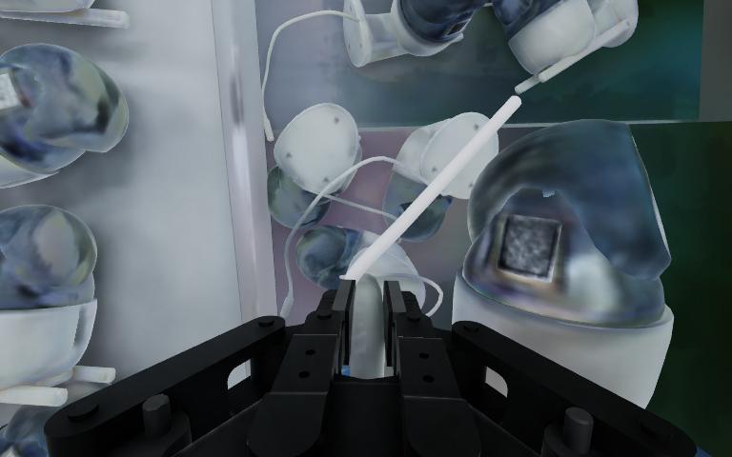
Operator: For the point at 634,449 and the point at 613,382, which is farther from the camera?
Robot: point at 613,382
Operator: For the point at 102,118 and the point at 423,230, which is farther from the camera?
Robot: point at 423,230
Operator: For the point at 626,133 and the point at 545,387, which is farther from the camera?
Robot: point at 626,133
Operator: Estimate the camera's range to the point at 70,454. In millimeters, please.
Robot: 63
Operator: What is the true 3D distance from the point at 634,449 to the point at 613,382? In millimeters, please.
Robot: 66
